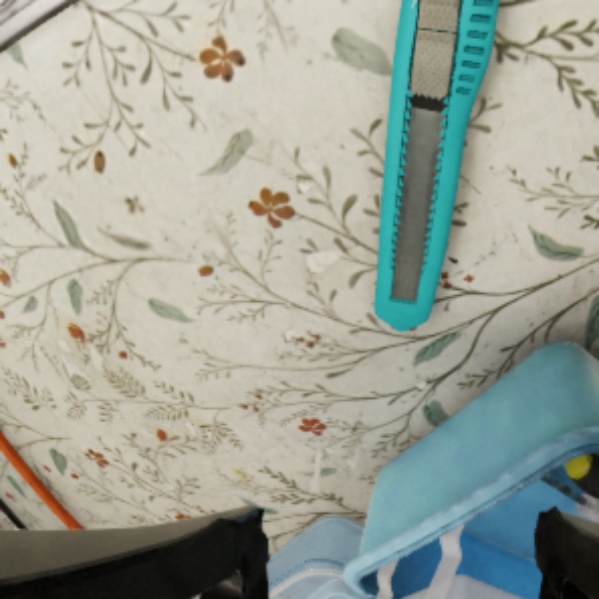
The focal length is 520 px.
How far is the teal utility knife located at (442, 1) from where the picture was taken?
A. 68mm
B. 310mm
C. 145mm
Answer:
C. 145mm
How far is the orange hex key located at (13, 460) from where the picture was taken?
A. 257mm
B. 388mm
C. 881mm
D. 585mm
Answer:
B. 388mm
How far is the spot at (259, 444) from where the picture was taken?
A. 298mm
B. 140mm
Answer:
A. 298mm
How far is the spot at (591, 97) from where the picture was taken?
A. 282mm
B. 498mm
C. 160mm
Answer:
C. 160mm
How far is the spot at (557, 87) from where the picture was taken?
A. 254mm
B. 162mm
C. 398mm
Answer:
B. 162mm
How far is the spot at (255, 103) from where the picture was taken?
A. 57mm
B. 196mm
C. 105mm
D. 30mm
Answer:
B. 196mm
